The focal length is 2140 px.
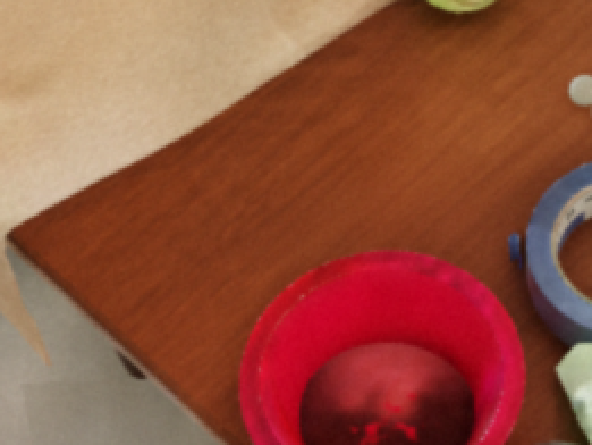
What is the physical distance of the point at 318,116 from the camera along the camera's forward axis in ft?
4.023

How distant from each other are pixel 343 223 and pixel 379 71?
103 mm

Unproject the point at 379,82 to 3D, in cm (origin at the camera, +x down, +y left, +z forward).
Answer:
(-8.0, -4.8, 123.4)

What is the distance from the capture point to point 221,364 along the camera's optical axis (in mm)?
1152

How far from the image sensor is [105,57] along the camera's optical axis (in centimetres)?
124.9

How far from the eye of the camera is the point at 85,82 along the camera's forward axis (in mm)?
1239

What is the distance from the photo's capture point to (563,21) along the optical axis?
124.4 cm

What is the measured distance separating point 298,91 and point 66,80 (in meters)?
0.133

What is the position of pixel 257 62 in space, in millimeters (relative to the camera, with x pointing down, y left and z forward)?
(-92, 22, 1240)

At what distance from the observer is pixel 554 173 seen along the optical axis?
119.3 cm

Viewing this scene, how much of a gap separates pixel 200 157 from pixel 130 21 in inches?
3.96

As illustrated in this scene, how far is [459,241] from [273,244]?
4.06 inches

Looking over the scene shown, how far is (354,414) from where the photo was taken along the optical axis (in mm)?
1119

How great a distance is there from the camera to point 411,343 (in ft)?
3.748
